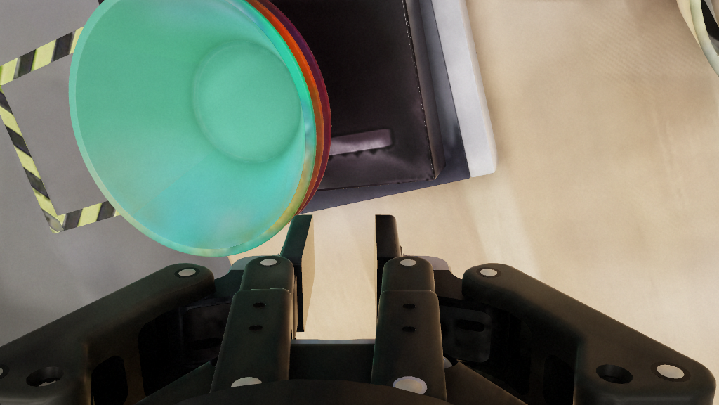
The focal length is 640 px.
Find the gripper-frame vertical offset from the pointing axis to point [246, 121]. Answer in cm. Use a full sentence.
The TCP, moving up or down in the gripper's own frame to center on point [246, 121], needs to go 1.4 centimetres up.
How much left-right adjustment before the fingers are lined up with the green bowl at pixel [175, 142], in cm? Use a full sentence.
Lining my fingers up with the green bowl at pixel [175, 142] takes a sideways move of 8.8 centimetres left.
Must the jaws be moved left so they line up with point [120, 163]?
yes
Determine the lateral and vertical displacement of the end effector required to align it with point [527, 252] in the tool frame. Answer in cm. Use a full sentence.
The alignment correction needed for point [527, 252] in the end effector's frame is 10.1 centimetres right and 6.5 centimetres down.
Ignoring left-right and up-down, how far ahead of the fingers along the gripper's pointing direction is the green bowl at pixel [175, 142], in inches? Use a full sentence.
Moving straight along its axis, the tool tip reaches the level of the green bowl at pixel [175, 142] after 5.1 inches.
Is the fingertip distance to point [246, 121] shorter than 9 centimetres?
no
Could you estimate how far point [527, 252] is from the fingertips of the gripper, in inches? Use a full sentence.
From the fingertips, the distance to point [527, 252] comes to 7.6 inches.
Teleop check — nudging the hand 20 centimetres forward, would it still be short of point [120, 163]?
no
